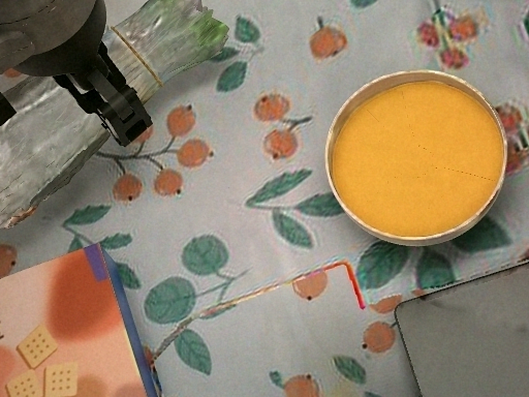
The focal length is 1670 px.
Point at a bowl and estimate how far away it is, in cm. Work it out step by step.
Position in the image: (332, 142)
Edges: (324, 157), (507, 157)
Size in the image = 507 − 324 = 183 px
Actual size ≈ 11.9 cm
Depth = focal length × actual size ÷ size in the image = 1670 × 11.9 ÷ 183 = 108.6 cm
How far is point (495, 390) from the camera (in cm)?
106.7
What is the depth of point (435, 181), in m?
1.087
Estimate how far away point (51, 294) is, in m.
1.099
